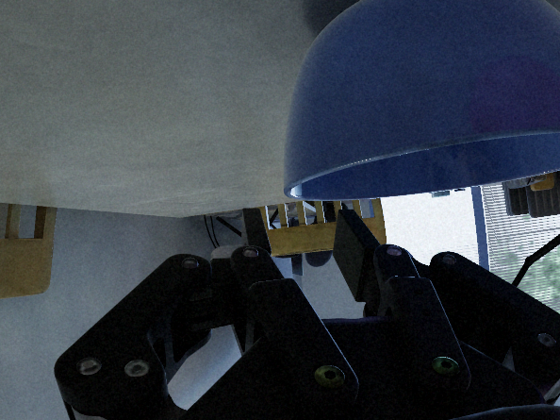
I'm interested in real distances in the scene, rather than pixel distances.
point (139, 352) to point (125, 185) dist:
17.6 in
3D distance between the blue bowl at (390, 55) and point (54, 195):
19.5 in
point (45, 184) ↔ point (408, 312) distance:
17.0 in
camera-to-point (408, 312) distance:
3.6 in
measured depth of the blue bowl at (390, 55):
4.3 in
point (54, 195) z distance from camera:
19.0 in
nearer of point (45, 184) and point (125, 185):
point (45, 184)
